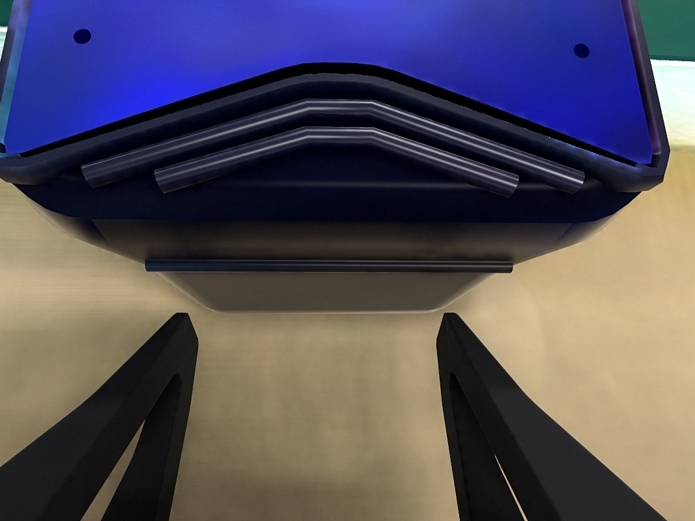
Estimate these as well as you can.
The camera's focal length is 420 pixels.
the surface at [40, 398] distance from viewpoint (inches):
6.2
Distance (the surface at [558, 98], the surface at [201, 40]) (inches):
2.7
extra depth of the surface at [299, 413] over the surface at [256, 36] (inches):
3.3
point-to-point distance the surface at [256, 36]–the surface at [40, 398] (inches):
6.3
